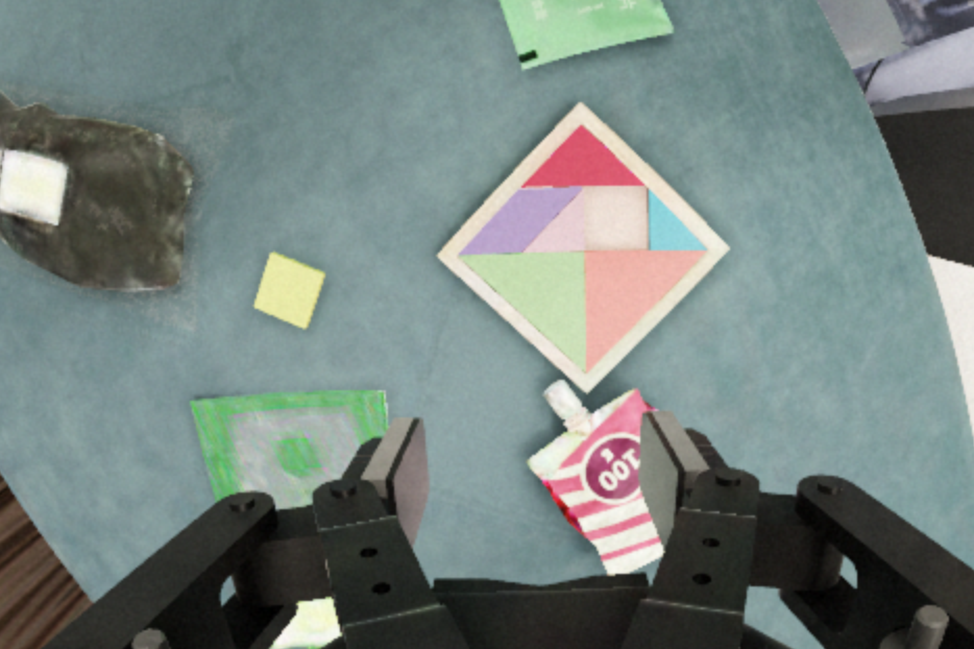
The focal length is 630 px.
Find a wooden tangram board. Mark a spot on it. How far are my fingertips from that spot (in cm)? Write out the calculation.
Where the fingertips would meet: pixel (533, 456), depth ≈ 15.3 cm
Wooden tangram board: pixel (624, 230), depth ≈ 34.9 cm
Forward = object depth - fingertip depth = 34.9 - 15.3 = 19.6 cm
Right of the fingertips ≈ 5.5 cm
Down from the fingertips ≈ -9.6 cm
Total distance = √(forward² + right² + down²) = √(19.6² + 5.5² + (-9.6)²) = 22.5 cm
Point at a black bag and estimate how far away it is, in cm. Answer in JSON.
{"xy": [49, 222], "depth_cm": 31.2}
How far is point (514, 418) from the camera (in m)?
0.382
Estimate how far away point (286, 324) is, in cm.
36.4
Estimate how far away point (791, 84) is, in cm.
32.5
